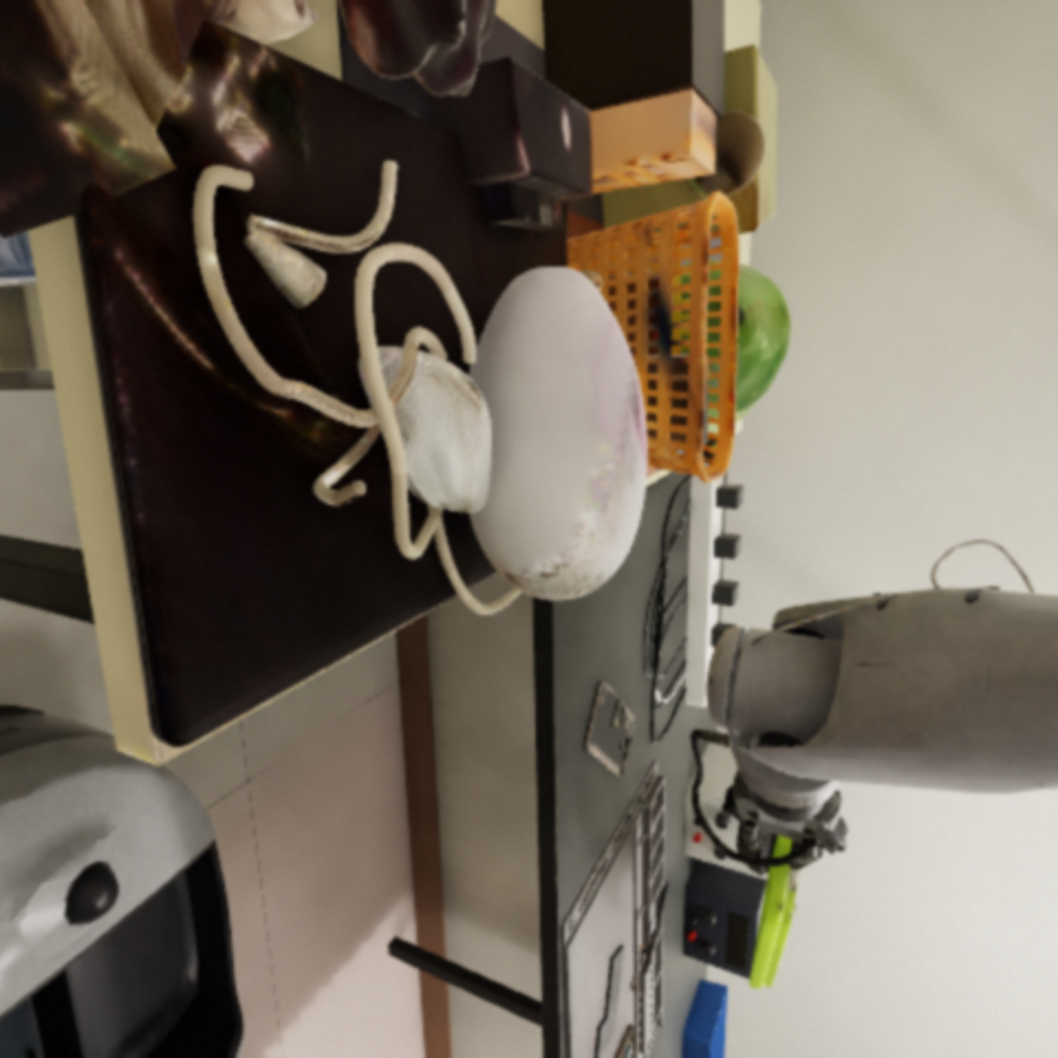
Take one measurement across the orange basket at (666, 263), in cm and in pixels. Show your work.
Actual size ≈ 16.6 cm
Opposite edges: (645, 218), (727, 470)
Size in the image = √((727 − 645)² + (470 − 218)²) = 265 px
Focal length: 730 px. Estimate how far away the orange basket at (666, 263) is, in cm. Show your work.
Depth = focal length × actual size / size in the image = 730 × 16.6 / 265 = 45.7 cm
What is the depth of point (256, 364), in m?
0.203
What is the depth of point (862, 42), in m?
0.961
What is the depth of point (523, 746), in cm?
149.9
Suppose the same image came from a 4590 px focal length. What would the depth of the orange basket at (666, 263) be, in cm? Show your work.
Depth = focal length × actual size / size in the image = 4590 × 16.6 / 265 = 287.5 cm
